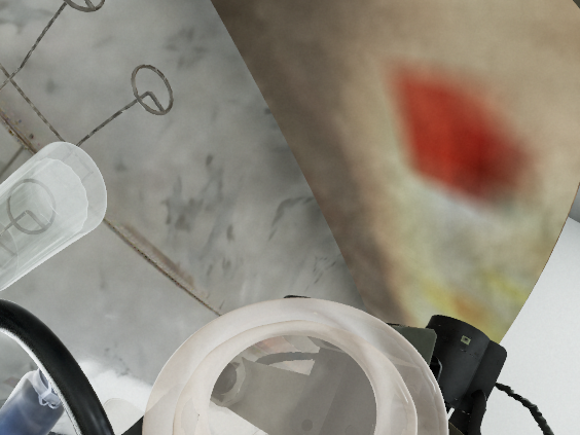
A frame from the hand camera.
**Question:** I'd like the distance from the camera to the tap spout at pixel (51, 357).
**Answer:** The range from the camera to the tap spout at pixel (51, 357) is 4.5 inches.

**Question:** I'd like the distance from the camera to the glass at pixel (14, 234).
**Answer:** The range from the camera to the glass at pixel (14, 234) is 5.0 inches.

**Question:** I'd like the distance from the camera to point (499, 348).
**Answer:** The range from the camera to point (499, 348) is 7.5 inches.

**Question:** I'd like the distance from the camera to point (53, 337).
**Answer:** The range from the camera to point (53, 337) is 4.9 inches.

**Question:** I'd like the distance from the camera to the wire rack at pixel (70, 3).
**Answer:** The range from the camera to the wire rack at pixel (70, 3) is 4.4 inches.

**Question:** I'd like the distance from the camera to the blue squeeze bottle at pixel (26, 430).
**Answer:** The range from the camera to the blue squeeze bottle at pixel (26, 430) is 7.0 inches.

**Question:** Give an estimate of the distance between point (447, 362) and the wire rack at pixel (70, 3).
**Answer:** distance from point (447, 362) to the wire rack at pixel (70, 3) is roughly 12.8 inches

